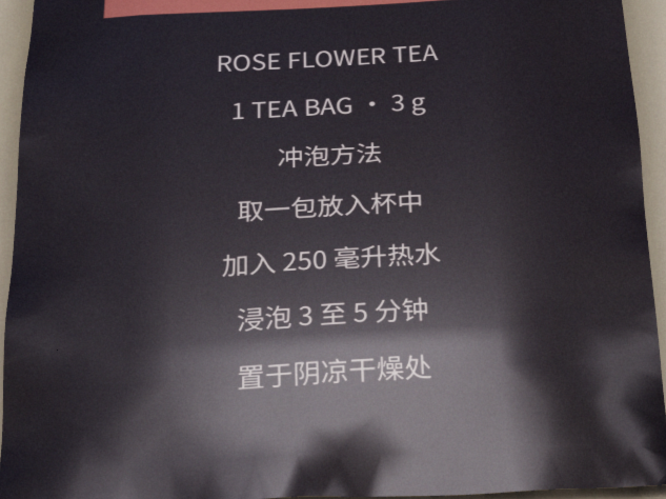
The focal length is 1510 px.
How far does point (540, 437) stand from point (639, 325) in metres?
0.019

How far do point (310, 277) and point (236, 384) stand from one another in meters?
0.016

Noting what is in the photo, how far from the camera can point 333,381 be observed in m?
0.183

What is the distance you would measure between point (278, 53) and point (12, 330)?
0.166 ft

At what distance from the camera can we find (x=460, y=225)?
0.190 metres

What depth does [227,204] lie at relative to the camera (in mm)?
193

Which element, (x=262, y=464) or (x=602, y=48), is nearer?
(x=262, y=464)

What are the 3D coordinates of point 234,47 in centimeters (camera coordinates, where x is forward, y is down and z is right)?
(20.3, -2.7, -1.3)

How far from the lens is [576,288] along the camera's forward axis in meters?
0.186

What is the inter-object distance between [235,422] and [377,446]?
17mm

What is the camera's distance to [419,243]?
0.189 meters

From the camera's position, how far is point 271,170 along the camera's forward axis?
19.5 centimetres

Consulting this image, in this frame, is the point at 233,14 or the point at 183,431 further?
the point at 233,14

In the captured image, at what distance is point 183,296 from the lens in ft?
0.618

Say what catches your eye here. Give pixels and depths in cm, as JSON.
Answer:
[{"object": "black packet", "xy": [305, 286], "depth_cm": 18.8}]

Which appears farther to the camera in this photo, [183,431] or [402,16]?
[402,16]

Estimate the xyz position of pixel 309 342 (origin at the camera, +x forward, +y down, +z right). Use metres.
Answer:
(0.185, 0.011, -0.003)

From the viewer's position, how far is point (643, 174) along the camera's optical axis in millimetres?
200
